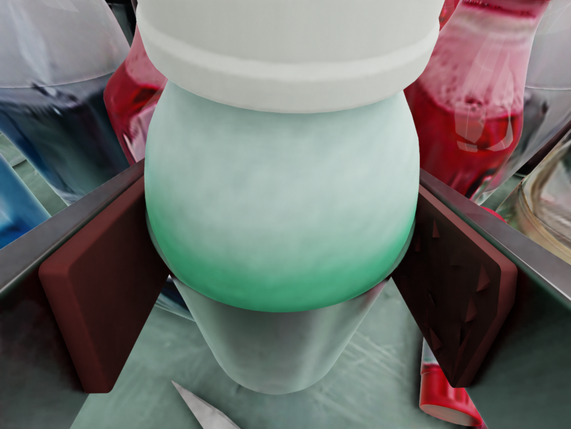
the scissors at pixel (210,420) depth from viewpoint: 14cm
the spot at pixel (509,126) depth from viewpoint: 11cm
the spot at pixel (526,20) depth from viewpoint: 10cm
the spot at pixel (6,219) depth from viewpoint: 15cm
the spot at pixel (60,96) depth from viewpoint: 13cm
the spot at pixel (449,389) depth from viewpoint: 13cm
